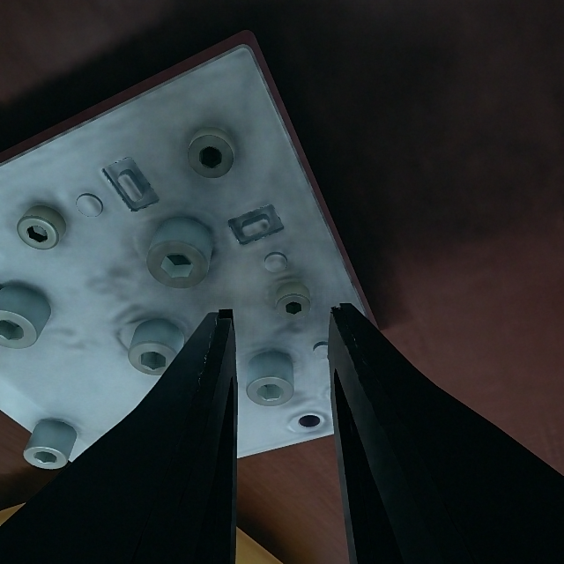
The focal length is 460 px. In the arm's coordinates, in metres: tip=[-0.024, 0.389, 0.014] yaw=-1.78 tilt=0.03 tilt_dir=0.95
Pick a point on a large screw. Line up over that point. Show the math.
Large screw: at (274, 369)
Going straight down, the gripper lands at: (281, 307)
Offset right in the picture ~ -0.002 m
Offset up in the picture ~ -0.020 m
Picture right, in the arm's axes = (cos(yaw), sin(yaw)) = (cos(-1.78), sin(-1.78)) = (-0.208, -0.978)
Picture up, in the arm's axes = (-sin(yaw), cos(yaw)) = (0.978, -0.208)
Move = offset right * picture right + offset up * picture up = -0.002 * (-0.208, -0.978) + (-0.020) * (0.978, -0.208) = (-0.019, 0.006) m
Target = tip + move = (-0.024, 0.389) + (-0.019, 0.006) = (-0.043, 0.395) m
Length of the move = sqrt((-0.019)**2 + 0.006**2) = 0.01992 m
Lined up before moving (within 0.02 m)? 0.01992 < 0.02, so yes
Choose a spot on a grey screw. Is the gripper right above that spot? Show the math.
Grey screw: at (34, 233)
Going straight down, the gripper lands at: (281, 307)
Offset right in the picture ~ -0.050 m
Offset up in the picture ~ 0.020 m
Picture right, in the arm's axes = (cos(yaw), sin(yaw)) = (cos(-1.78), sin(-1.78)) = (-0.208, -0.978)
Picture up, in the arm's axes = (-sin(yaw), cos(yaw)) = (0.978, -0.208)
Move = offset right * picture right + offset up * picture up = -0.050 * (-0.208, -0.978) + 0.020 * (0.978, -0.208) = (0.030, 0.045) m
Target = tip + move = (-0.024, 0.389) + (0.030, 0.045) = (0.006, 0.434) m
Length of the move = sqrt(0.030**2 + 0.045**2) = 0.054 m
Lined up (within 0.02 m)? 0.054 >= 0.02, so no
